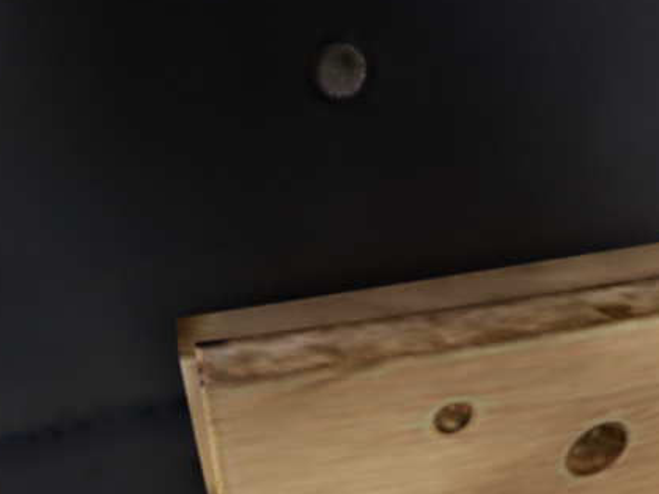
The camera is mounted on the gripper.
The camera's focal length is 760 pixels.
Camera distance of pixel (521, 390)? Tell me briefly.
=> Maybe 13.0 centimetres.
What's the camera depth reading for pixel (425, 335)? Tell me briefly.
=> About 12.6 centimetres.
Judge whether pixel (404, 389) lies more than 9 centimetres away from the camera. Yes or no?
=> Yes
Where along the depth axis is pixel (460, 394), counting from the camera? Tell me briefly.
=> Maybe 12.7 centimetres.
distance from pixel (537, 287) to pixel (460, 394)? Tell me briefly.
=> About 2.8 centimetres.
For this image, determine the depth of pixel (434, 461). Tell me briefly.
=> Roughly 13.3 centimetres.
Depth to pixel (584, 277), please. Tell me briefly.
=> Somewhere near 14.2 centimetres.
